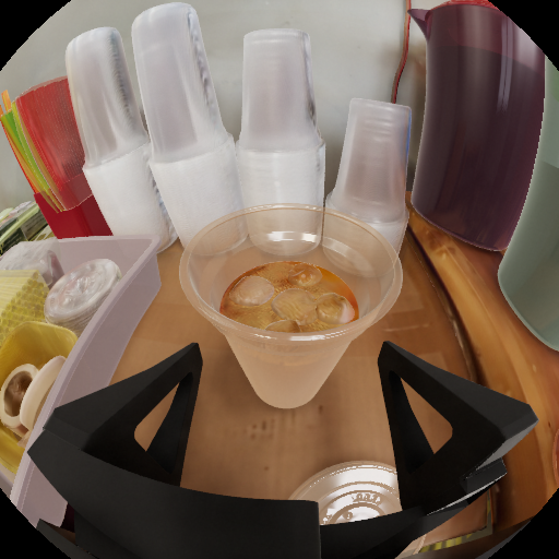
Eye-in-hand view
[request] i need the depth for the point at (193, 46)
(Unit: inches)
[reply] approx. 4.7 inches
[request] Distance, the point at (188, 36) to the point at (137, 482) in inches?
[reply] approx. 9.8 inches
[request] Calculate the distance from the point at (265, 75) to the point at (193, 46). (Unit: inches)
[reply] approx. 2.7 inches
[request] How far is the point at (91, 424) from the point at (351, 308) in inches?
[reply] approx. 4.2 inches
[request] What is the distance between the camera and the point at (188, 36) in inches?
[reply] approx. 4.3 inches
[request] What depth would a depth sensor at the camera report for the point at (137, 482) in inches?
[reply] approx. 1.1 inches
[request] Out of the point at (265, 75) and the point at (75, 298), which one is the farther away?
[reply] the point at (75, 298)
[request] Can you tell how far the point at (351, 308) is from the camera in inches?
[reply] approx. 4.2 inches
